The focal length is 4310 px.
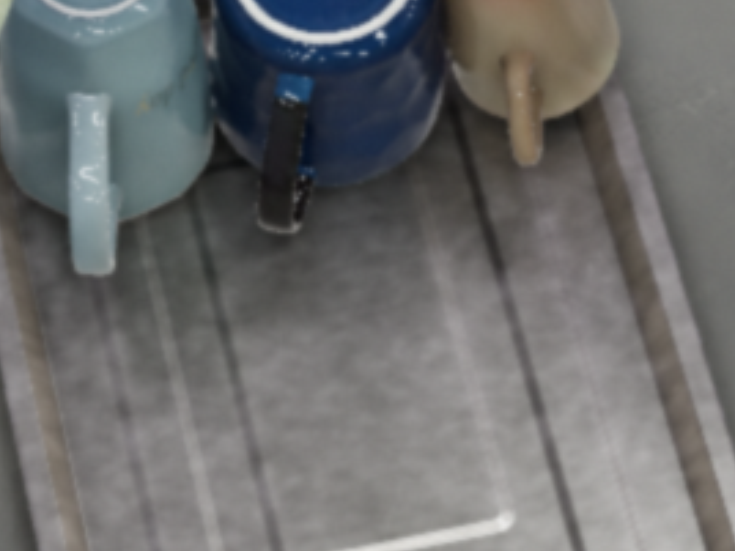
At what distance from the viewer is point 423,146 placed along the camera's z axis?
167.3cm

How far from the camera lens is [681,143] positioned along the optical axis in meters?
1.675

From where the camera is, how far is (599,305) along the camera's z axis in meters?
1.636

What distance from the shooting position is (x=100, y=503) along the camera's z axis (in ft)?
5.231

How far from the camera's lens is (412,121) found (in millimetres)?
1646

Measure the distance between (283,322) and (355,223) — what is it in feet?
0.168

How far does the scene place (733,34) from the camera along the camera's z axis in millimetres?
1700

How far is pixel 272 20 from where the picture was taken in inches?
62.90

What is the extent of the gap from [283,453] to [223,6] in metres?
0.168

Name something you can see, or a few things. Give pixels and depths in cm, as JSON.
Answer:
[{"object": "tall grey blue mug", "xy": [83, 9], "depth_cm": 156.9}, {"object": "dark blue mug", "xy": [308, 15], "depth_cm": 160.3}]

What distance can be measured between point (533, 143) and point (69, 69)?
182mm

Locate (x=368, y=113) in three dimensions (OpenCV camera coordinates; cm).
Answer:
(0.1, -6.1, 162.3)

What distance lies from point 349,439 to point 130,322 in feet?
0.320

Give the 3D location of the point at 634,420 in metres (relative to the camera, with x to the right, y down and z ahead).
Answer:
(0.100, 0.054, 1.611)

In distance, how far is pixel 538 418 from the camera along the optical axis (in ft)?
5.287
